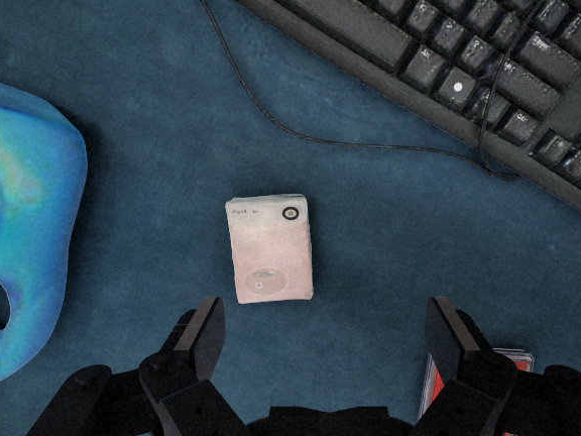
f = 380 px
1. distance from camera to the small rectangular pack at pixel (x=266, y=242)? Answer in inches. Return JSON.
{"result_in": 9.9}
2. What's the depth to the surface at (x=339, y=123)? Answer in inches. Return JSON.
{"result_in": 9.8}
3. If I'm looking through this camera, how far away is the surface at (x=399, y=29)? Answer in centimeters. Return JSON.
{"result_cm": 21.2}
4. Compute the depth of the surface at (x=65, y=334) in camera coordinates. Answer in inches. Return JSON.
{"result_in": 12.6}
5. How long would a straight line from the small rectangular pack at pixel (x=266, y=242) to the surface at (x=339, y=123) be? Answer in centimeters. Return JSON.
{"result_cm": 9.3}
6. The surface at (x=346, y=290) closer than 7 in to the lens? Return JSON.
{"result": false}
